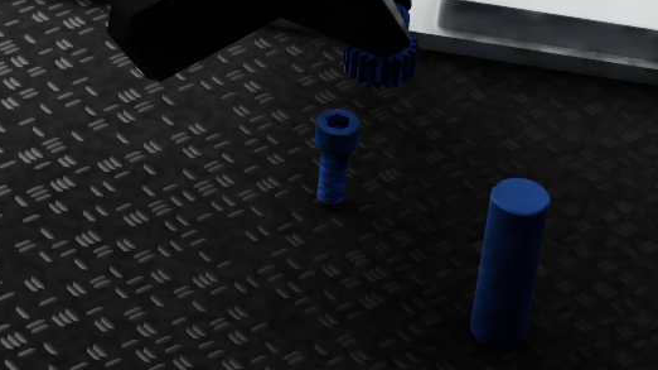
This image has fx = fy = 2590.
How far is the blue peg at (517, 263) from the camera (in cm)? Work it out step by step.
Real span ≈ 1.6 cm
Opposite edges: (481, 258), (538, 267)
Span in pixels = sqrt((538 - 481)^2 + (267 - 258)^2) = 58 px
Depth = focal length * real span / span in pixels = 2590 * 1.6 / 58 = 71.4 cm
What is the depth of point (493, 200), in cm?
70.2
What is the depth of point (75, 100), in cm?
80.7
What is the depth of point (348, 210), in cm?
77.3
